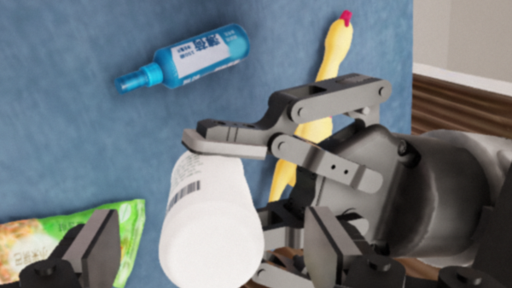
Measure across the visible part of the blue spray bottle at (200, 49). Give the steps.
Actual size ~ 4.3 cm
Edge pixels: (195, 35), (209, 73)
Size in the image = sqrt((209 - 195)**2 + (73 - 35)**2) = 40 px
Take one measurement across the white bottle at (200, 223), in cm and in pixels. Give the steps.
Actual size ~ 3.5 cm
Edge pixels: (164, 218), (262, 233)
Size in the image = sqrt((262 - 164)**2 + (233 - 218)**2) = 99 px
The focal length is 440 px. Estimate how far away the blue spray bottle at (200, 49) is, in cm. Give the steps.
Depth = focal length * actual size / size in the image = 440 * 4.3 / 40 = 47.3 cm
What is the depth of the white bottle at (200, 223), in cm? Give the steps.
Depth = focal length * actual size / size in the image = 440 * 3.5 / 99 = 15.6 cm
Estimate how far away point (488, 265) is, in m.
0.219
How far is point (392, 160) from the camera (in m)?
0.242
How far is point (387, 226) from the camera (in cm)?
25.0
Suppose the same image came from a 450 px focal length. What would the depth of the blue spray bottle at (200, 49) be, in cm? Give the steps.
Depth = focal length * actual size / size in the image = 450 * 4.3 / 40 = 48.4 cm
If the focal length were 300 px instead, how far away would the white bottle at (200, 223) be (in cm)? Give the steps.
Depth = focal length * actual size / size in the image = 300 * 3.5 / 99 = 10.6 cm
